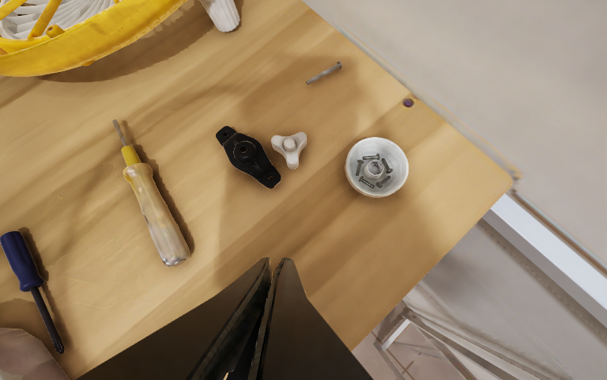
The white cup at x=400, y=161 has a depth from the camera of 16.2 cm.
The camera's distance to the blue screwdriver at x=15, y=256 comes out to 15.2 cm.
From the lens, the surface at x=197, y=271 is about 15.5 cm away.
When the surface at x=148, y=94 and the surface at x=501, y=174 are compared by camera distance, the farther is the surface at x=148, y=94.
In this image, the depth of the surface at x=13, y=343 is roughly 13.6 cm.
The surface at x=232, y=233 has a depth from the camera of 16.1 cm.
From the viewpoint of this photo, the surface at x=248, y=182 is 16.9 cm away.
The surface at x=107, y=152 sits 17.9 cm from the camera.
